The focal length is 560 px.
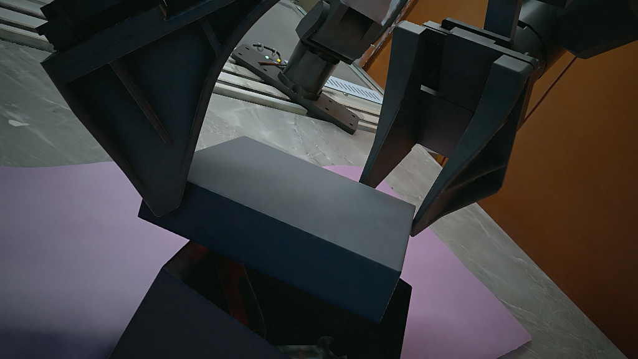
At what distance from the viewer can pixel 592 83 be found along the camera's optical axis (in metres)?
0.800

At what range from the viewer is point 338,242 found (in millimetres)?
257

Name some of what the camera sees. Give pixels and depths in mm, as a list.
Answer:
- dark blue box lid (330, 227): 273 mm

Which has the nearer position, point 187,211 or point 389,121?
point 187,211

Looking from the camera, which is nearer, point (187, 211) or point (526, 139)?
point (187, 211)

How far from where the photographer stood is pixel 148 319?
0.264 meters

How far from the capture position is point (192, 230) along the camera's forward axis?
26.8cm

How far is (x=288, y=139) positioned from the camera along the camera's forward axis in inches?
25.14

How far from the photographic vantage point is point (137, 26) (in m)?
0.211

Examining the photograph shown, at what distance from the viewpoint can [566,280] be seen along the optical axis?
0.803 meters

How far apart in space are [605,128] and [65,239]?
2.349ft

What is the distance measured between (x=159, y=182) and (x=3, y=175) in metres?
0.154

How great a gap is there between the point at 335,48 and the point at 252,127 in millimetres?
184

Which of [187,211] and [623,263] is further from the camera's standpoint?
[623,263]

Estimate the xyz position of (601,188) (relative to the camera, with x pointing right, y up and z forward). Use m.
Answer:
(0.391, -0.013, 0.772)

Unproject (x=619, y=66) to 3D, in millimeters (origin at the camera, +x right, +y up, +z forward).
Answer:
(418, 157, 775)

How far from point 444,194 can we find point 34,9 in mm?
449

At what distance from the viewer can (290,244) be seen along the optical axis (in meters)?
0.259
